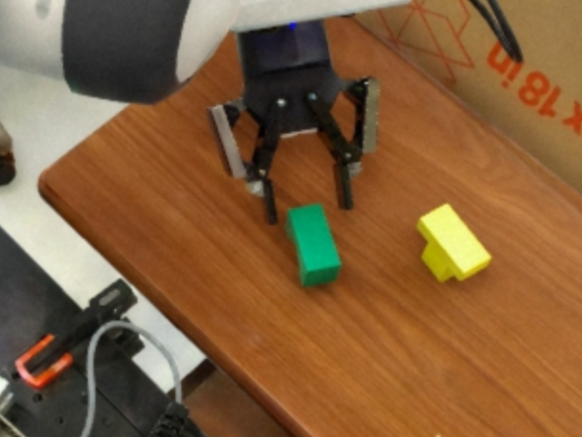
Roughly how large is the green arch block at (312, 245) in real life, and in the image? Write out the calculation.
Actual size ≈ 6.6 cm
Edges: (300, 208), (324, 282)
Apparent size = √((324 − 300)² + (282 − 208)²) = 78 px
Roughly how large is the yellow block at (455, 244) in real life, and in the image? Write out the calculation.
Actual size ≈ 6.3 cm
Edges: (429, 211), (476, 270)
Apparent size = √((476 − 429)² + (270 − 211)²) = 75 px
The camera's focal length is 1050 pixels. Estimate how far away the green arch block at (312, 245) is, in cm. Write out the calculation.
Depth = focal length × actual size ÷ apparent size = 1050 × 6.6 ÷ 78 = 88.8 cm
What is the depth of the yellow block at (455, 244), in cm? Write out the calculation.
Depth = focal length × actual size ÷ apparent size = 1050 × 6.3 ÷ 75 = 88.2 cm
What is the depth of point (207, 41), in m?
0.384
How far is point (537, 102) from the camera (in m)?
0.967
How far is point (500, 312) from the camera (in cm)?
88.6
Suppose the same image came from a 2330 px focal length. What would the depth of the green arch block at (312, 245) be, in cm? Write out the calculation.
Depth = focal length × actual size ÷ apparent size = 2330 × 6.6 ÷ 78 = 197.2 cm
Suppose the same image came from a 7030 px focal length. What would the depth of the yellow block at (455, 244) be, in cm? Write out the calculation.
Depth = focal length × actual size ÷ apparent size = 7030 × 6.3 ÷ 75 = 590.5 cm
